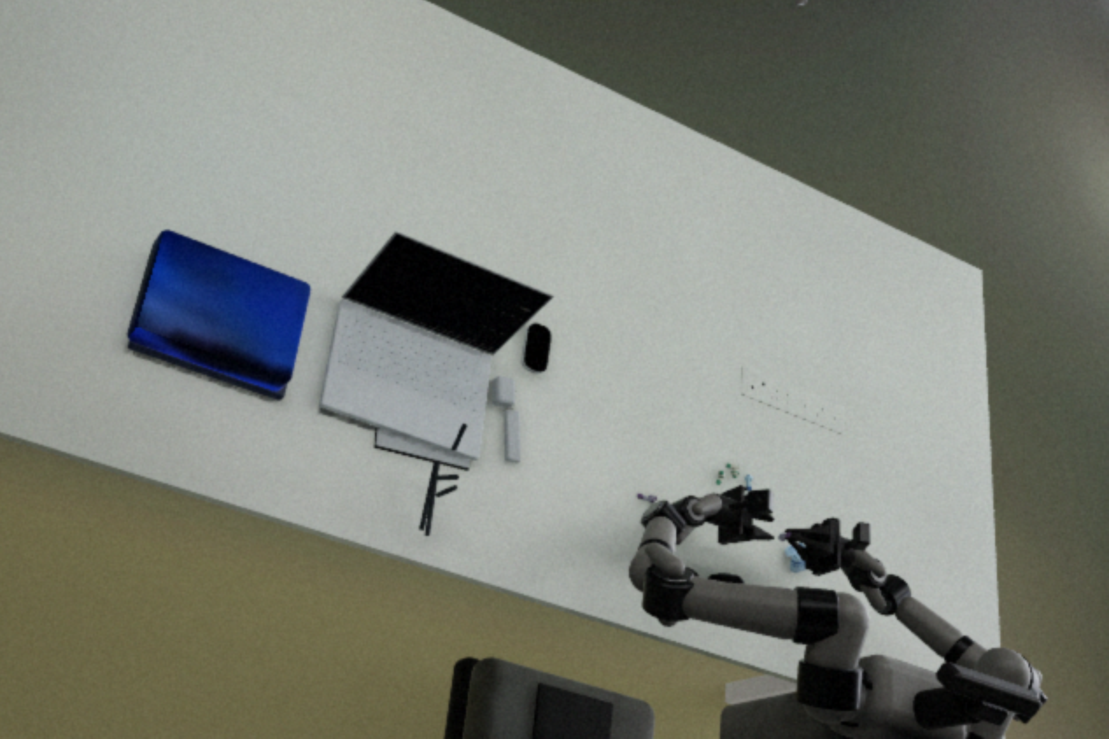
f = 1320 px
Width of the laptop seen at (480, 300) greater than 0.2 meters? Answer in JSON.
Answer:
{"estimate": true}
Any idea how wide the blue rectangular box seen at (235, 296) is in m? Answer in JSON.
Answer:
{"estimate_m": 0.28}
